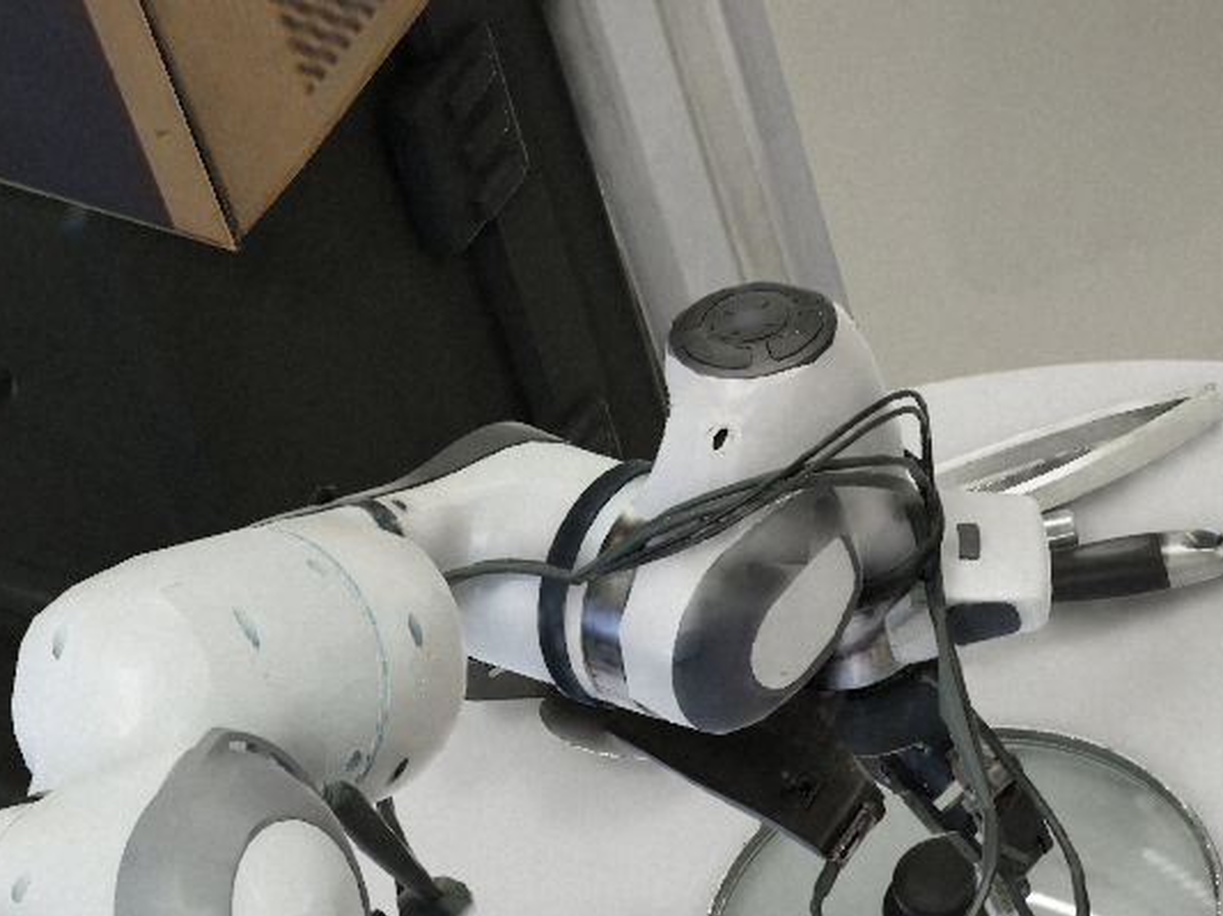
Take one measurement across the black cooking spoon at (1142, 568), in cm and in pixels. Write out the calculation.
Actual span ≈ 2.9 cm
Opposite edges: (1137, 535), (1147, 594)
Span in pixels = √((1147 - 1137)² + (594 - 535)²) = 60 px
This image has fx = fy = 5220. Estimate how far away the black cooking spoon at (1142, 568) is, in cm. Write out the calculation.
Depth = focal length · actual span / span in pixels = 5220 · 2.9 / 60 = 252.3 cm
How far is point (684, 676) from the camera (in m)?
2.073
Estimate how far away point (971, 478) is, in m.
2.587
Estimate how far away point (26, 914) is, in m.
1.765
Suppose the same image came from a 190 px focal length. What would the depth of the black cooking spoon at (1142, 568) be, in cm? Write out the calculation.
Depth = focal length · actual span / span in pixels = 190 · 2.9 / 60 = 9.2 cm
